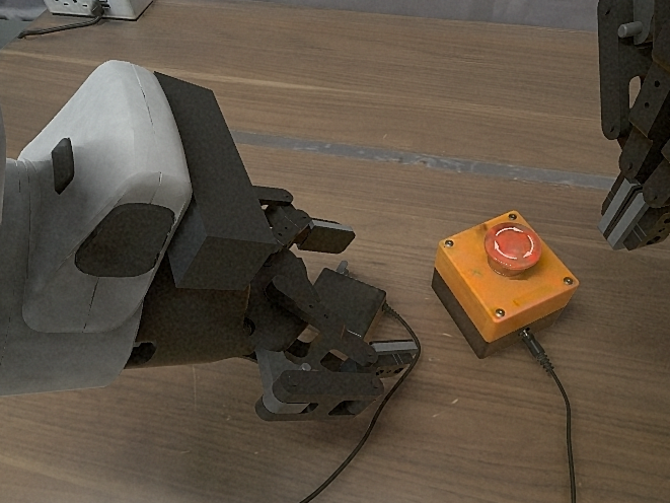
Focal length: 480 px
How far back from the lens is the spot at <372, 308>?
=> 373 mm from the camera.
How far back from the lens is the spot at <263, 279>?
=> 249 mm from the camera.
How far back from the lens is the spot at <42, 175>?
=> 168 mm from the camera.
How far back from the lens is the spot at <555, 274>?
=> 338 mm from the camera.
